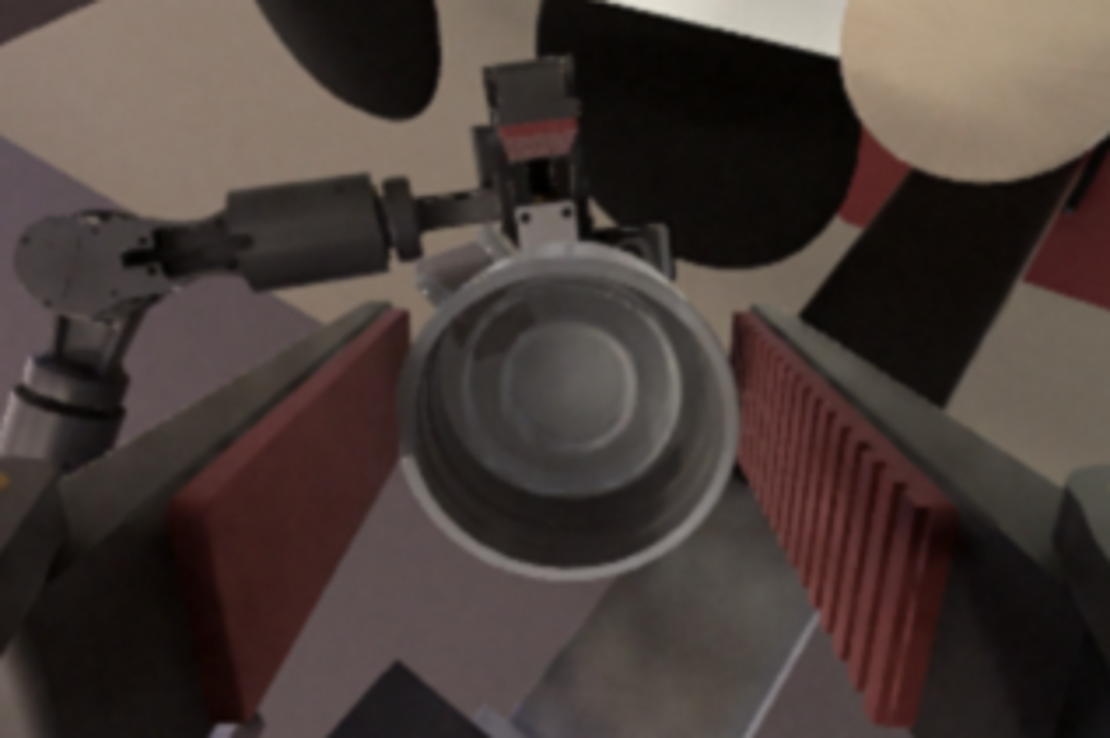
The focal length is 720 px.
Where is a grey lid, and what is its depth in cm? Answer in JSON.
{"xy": [551, 400], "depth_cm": 13.7}
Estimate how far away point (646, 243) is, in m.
0.309
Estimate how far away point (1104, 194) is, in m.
0.964
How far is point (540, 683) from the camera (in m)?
0.514
